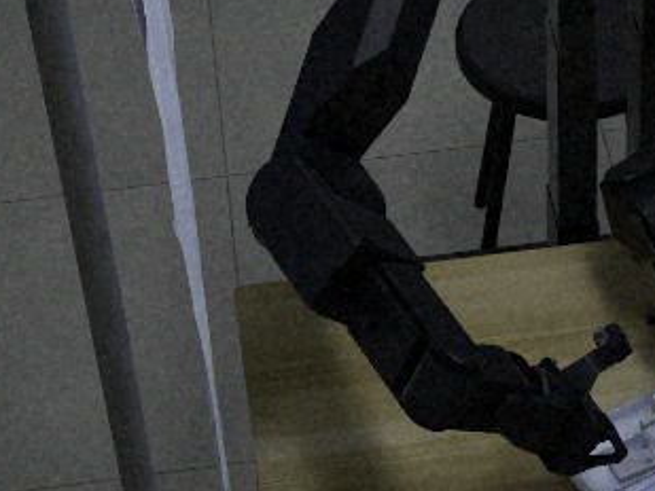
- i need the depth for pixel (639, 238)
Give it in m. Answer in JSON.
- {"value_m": 2.38}
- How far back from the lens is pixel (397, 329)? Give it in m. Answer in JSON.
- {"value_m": 2.16}
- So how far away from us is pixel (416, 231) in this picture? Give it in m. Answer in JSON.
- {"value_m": 3.68}
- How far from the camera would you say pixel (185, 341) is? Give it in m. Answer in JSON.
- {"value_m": 3.55}
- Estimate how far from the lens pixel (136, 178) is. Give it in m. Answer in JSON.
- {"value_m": 3.82}
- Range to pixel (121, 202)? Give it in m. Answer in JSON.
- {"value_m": 3.78}
